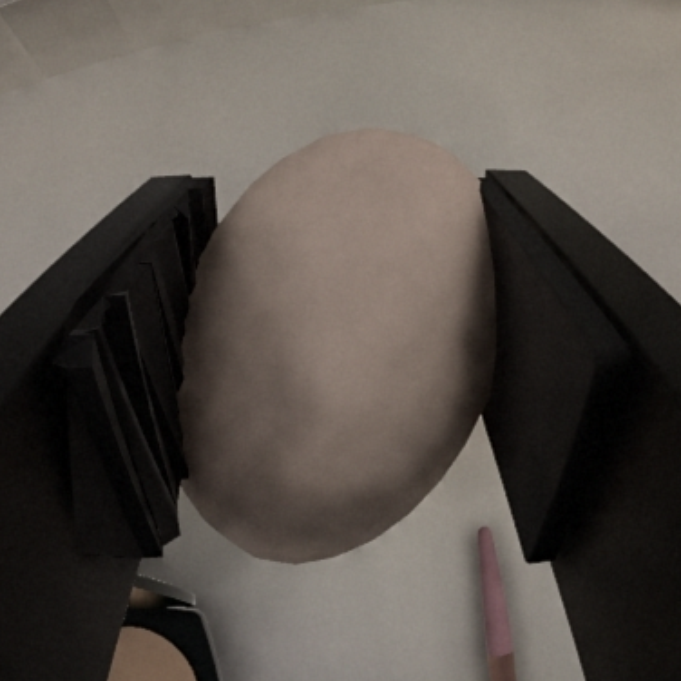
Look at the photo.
**Need depth of point (x=484, y=455) from the camera.**
213 millimeters

**What's the additional depth of point (x=560, y=163) compared with the beige makeup sponge seen at (x=374, y=316)?**
87 millimeters

**How far is the beige makeup sponge seen at (x=374, y=316) located from point (x=410, y=611)?**
184 millimeters

**Camera-to-point (x=143, y=115) range?**
161 millimeters

**If I'm looking through this camera, how far away is point (x=366, y=2)?**
165 millimeters

**Say which is nearer to the lens: point (x=410, y=611) or point (x=182, y=78).**
Point (x=182, y=78)

**How far away from the viewer does point (x=497, y=267) sit?**
61 millimeters

